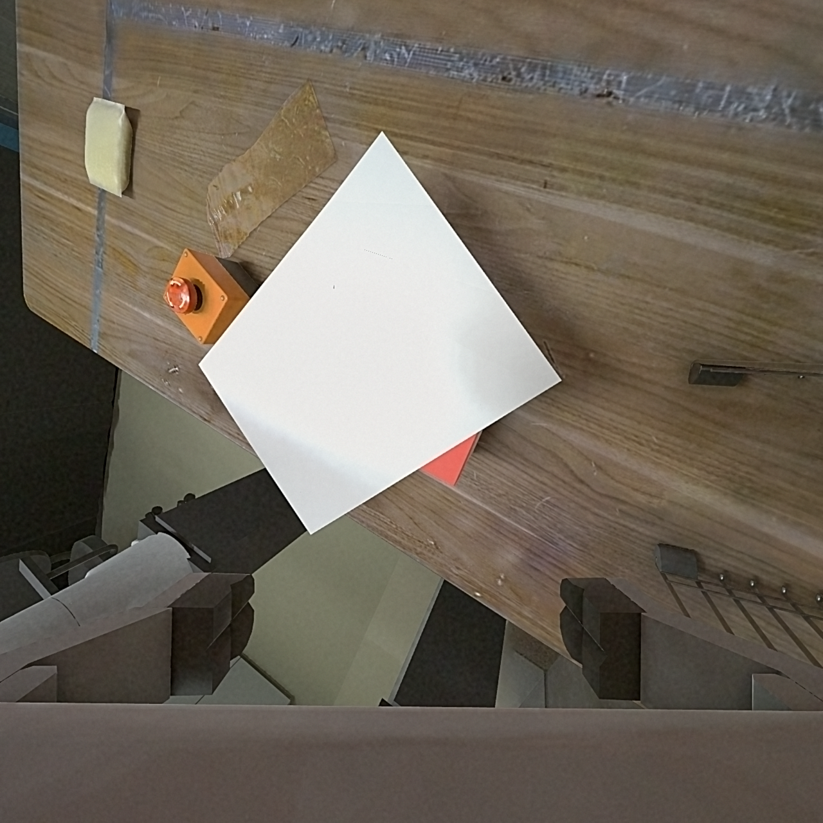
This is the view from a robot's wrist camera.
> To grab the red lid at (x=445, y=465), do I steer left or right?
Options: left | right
right
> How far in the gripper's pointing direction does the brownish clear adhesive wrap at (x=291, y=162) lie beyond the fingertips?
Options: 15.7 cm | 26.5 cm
26.5 cm
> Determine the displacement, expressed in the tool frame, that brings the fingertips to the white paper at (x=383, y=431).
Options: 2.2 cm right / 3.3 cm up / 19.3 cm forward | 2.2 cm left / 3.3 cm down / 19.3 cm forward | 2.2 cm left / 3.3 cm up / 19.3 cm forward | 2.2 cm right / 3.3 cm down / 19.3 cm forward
2.2 cm left / 3.3 cm up / 19.3 cm forward
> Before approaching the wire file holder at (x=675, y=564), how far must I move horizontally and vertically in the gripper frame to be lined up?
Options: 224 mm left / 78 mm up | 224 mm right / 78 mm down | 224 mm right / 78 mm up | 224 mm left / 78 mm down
224 mm right / 78 mm down
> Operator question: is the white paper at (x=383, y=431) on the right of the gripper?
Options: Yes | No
No
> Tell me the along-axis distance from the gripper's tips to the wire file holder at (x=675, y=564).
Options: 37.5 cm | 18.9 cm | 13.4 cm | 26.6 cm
18.9 cm
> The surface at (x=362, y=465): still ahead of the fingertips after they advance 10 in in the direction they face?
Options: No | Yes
No
